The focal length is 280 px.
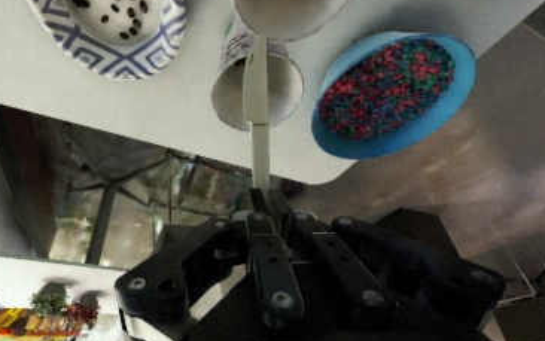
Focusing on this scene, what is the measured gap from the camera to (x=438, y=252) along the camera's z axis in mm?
116

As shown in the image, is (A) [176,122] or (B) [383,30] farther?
(A) [176,122]

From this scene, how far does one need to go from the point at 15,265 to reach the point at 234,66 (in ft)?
3.277

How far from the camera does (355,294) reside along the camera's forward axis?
0.266 feet

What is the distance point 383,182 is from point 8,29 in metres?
1.997

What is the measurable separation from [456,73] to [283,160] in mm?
254

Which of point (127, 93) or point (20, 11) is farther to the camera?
point (127, 93)

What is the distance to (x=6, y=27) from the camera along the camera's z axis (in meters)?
0.283

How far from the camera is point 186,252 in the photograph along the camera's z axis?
3.78 inches

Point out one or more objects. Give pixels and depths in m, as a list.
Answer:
- cream knife (250,110): 0.189 m
- patterned paper bowl (163,46): 0.313 m
- red plant (90,306): 0.991 m

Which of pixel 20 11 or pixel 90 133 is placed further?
pixel 90 133

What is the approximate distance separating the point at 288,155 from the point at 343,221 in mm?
393

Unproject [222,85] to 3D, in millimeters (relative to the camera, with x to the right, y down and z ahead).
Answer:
(-62, -89, 312)

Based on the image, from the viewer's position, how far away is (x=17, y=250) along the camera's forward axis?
3.760ft

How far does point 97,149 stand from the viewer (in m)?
1.374

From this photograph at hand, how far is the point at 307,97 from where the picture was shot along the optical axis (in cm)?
43.4

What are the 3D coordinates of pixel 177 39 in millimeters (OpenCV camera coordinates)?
(-108, -137, 301)

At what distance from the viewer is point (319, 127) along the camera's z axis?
414mm
